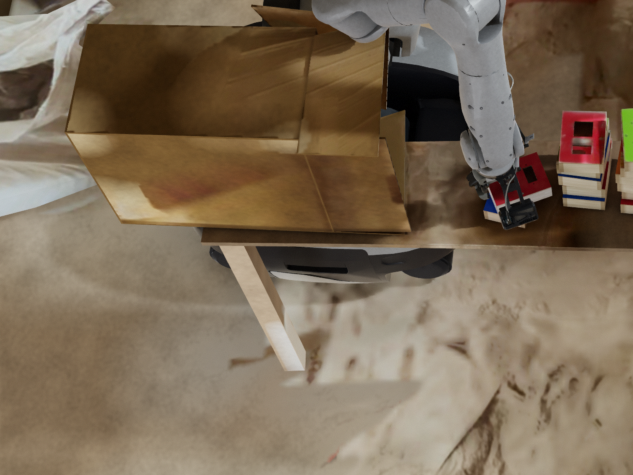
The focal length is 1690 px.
- At what distance from the camera does the wooden block seen at (594,183) appear?
A: 1.59 m
B: 3.21 m
- B
- The red block seen at (584,135) — depth?
A: 6.67 m
B: 3.19 m
- B
- how far the cardboard box seen at (160,135) from the red block seen at (584,135)
A: 1.12 m
B: 0.57 m
C: 0.40 m
D: 0.80 m
- D
- What's the distance from my viewpoint to the cardboard box seen at (160,135)?
A: 1.20 m
B: 0.75 m
C: 3.08 m
D: 1.92 m
- C
- what depth is the spot at pixel (8,23) at
A: 7.30 m
B: 4.51 m
- B
- Please report how much more distance separates the camera from the spot at pixel (413,120) than from the spot at pixel (511,129).
A: 1.24 m
B: 2.68 m
- A
- What is the depth value of the spot at pixel (211,177)?
A: 0.88 m
B: 6.13 m
C: 3.21 m
D: 1.68 m
- C
- Need depth of the spot at pixel (392,43) from the camera.
A: 2.00 m
B: 3.47 m
- B
